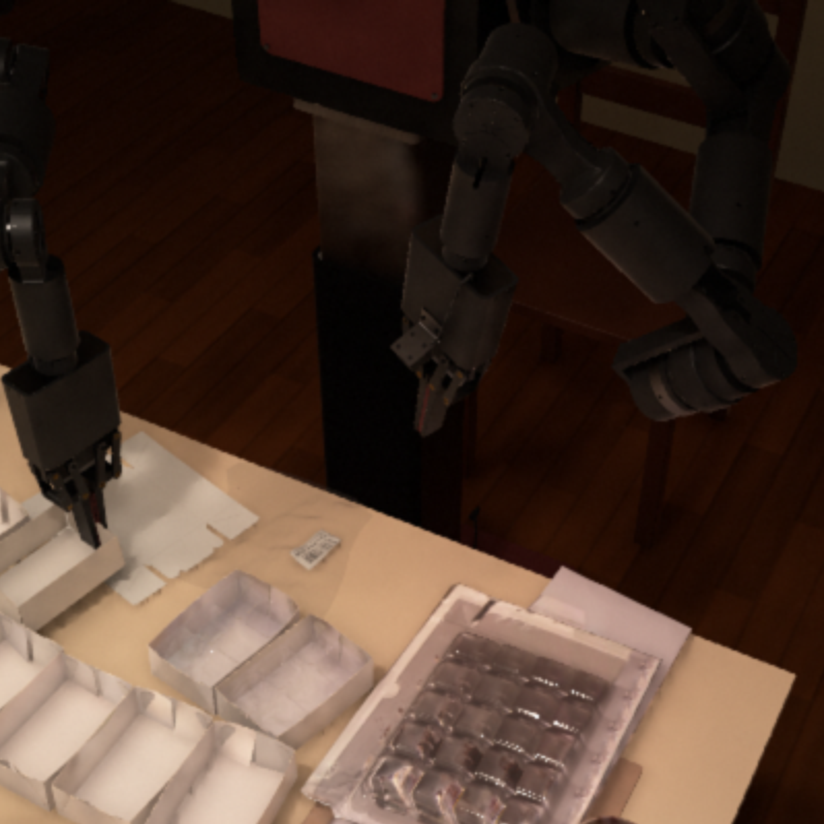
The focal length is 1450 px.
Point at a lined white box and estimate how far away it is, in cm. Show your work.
Location: (201, 692)
Endpoints: (174, 689), (266, 582)
Apparent size = sqrt((266 - 174)^2 + (689 - 582)^2) = 141 px
Physical size ≈ 13.5 cm
Distance = focal length * physical size / apparent size = 1450 * 13.5 / 141 = 138.8 cm
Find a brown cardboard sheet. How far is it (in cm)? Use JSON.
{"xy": [626, 777], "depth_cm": 132.7}
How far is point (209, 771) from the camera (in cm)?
130.7
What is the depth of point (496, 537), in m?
2.518
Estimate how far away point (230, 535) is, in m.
1.520
